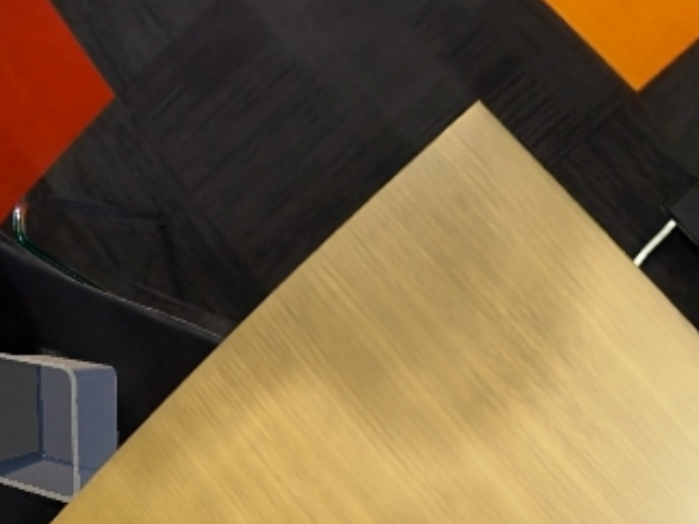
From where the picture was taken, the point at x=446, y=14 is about 1244 millimeters away.
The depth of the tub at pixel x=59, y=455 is 859 millimeters.
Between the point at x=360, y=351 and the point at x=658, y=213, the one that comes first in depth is the point at x=360, y=351.
